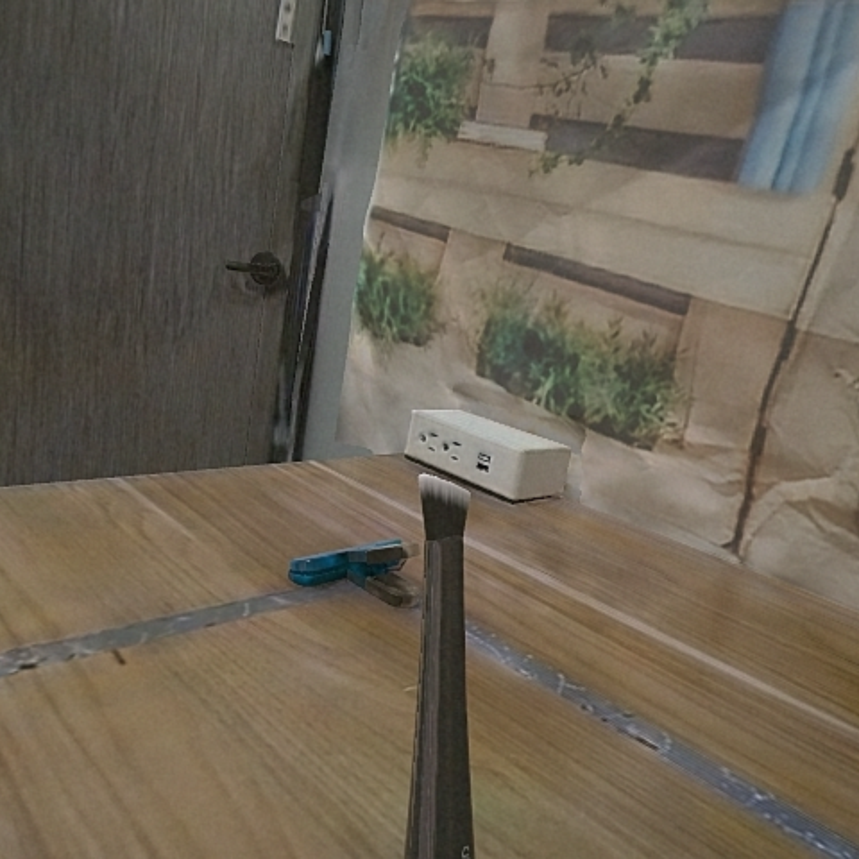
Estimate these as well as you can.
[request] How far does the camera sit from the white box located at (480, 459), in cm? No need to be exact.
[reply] 67
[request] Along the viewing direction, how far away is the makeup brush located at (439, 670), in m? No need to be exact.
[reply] 0.13
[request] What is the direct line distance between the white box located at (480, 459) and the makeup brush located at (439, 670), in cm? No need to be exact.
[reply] 54
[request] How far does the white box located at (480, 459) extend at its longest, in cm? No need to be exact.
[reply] 15
